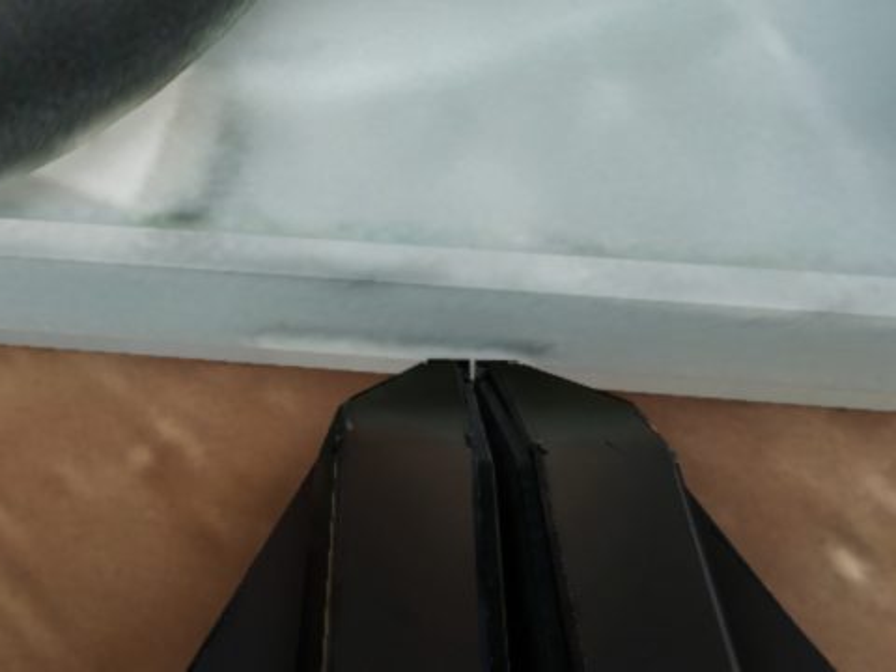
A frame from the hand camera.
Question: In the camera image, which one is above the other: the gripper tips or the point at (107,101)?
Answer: the point at (107,101)

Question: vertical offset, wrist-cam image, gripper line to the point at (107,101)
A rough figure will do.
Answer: up 2 centimetres

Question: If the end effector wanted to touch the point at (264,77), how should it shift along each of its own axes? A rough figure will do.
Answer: left 2 centimetres, then up 2 centimetres, then forward 2 centimetres

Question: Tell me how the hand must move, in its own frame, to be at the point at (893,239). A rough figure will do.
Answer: right 3 centimetres, then up 1 centimetre, then forward 1 centimetre

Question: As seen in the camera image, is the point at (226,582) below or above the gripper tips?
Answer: below

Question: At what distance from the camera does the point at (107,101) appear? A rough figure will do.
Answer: approx. 10 centimetres

